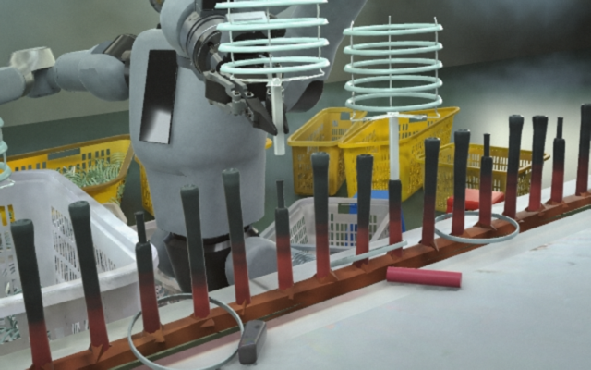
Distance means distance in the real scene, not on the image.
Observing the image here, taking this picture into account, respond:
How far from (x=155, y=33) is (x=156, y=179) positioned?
0.863 feet

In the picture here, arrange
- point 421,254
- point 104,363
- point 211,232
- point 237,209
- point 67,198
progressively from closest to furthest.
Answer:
point 104,363, point 237,209, point 421,254, point 211,232, point 67,198

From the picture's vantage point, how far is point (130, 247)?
1.185 meters

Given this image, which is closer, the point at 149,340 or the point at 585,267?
the point at 149,340

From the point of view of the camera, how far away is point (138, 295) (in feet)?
3.678

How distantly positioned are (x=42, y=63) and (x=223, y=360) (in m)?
1.167

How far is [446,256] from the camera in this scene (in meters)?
0.874

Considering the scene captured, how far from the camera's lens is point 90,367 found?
0.638m

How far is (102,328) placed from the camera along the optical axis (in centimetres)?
64.5

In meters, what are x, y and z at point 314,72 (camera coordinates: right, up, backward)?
(0.030, 0.176, -1.095)

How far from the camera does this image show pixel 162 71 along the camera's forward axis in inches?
47.61

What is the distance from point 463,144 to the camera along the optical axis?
862 millimetres

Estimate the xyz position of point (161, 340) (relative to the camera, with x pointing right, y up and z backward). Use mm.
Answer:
(-129, -150, -672)

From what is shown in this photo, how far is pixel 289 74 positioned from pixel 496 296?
49.0 centimetres

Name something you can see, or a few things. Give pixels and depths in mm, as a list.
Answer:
- red peg rack (335, 282): 783 mm
- ring (503, 240): 863 mm
- red cylinder (400, 276): 795 mm
- coil (319, 65): 668 mm

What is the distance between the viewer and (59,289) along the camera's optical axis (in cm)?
99.8

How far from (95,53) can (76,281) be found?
0.578 meters

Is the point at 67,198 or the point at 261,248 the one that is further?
the point at 67,198
